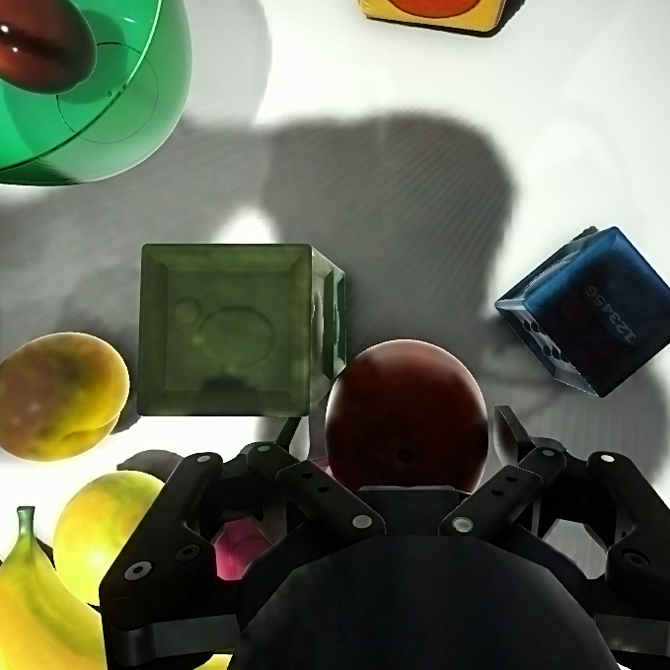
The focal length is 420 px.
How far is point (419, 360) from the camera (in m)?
0.176
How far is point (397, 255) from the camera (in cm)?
24.0
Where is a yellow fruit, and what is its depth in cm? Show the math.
Location: (72, 379)
Opposite edges: (56, 333), (56, 460)
Span in pixels = 460 - 333 = 127 px
True span ~ 5.9 cm
Depth = focal length * true span / span in pixels = 420 * 5.9 / 127 = 19.5 cm
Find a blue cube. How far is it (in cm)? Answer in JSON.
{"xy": [628, 309], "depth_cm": 18.5}
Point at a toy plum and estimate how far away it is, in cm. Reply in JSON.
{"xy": [39, 20], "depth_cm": 20.1}
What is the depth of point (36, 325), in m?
0.240
